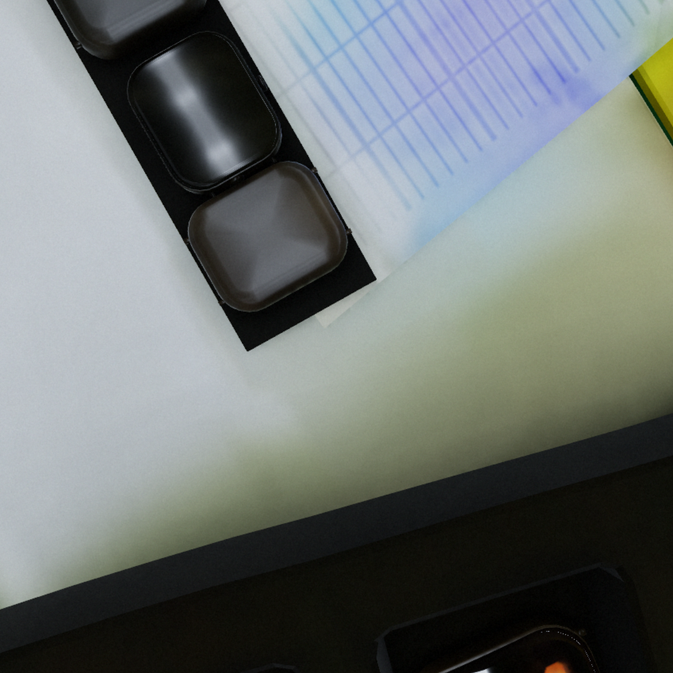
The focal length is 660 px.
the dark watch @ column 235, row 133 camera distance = 22.0 centimeters
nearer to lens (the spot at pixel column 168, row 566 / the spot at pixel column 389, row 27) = The spot at pixel column 168, row 566
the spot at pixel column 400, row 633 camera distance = 17.6 centimeters
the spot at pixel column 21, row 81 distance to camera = 23.3 centimeters
